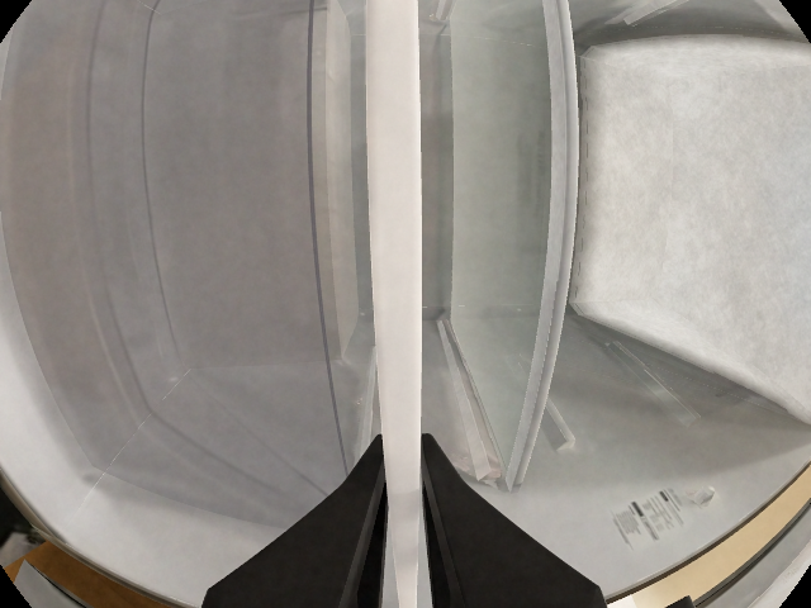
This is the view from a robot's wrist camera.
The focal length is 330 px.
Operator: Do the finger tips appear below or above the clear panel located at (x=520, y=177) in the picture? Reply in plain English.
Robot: In the picture, the finger tips are below the clear panel located at (x=520, y=177).
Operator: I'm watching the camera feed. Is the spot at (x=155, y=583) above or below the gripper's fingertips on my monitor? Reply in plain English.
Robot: The spot at (x=155, y=583) appears below the gripper's fingertips in the picture.
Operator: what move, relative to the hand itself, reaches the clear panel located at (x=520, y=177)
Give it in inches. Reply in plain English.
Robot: The arm brings its fingertips to the clear panel located at (x=520, y=177) by translating the gripper 2.9 inches to the right, 3.5 inches up and 5.1 inches forward.
